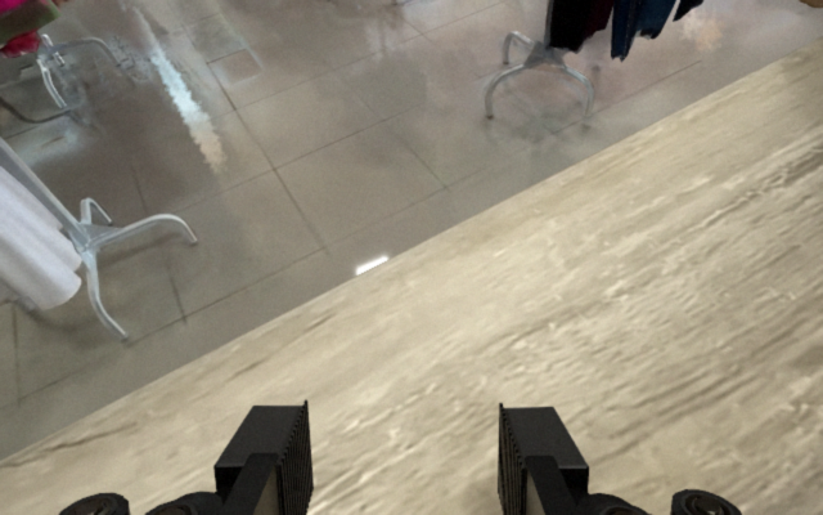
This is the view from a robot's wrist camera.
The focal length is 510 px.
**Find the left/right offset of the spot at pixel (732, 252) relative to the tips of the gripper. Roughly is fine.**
Roughly 8 inches to the right.

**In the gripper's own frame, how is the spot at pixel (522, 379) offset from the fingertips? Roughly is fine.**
In the end effector's own frame, reaching the spot at pixel (522, 379) takes a move of 2 inches to the right, 3 inches down and 7 inches forward.

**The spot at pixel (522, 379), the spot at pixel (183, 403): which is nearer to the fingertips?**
The answer is the spot at pixel (522, 379).

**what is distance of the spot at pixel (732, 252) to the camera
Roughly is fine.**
Roughly 13 inches from the viewpoint.

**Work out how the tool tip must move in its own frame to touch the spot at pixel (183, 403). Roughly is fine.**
Go 5 inches to the left, 4 inches down and 7 inches forward.

